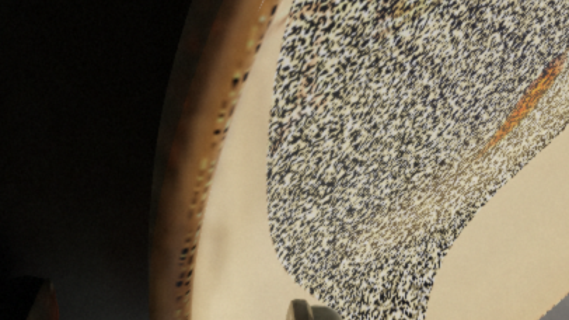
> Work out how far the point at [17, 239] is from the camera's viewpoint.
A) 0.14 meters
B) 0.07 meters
A)
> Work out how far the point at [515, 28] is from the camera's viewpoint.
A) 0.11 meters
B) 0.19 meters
B)
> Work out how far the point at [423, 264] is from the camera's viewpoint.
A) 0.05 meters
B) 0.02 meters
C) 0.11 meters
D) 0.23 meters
D)
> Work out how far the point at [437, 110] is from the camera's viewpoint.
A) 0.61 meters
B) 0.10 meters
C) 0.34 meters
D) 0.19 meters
D)
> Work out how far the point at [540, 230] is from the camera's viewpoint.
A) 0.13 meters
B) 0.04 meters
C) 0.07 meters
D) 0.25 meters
D)
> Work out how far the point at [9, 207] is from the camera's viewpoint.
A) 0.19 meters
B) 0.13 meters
B)
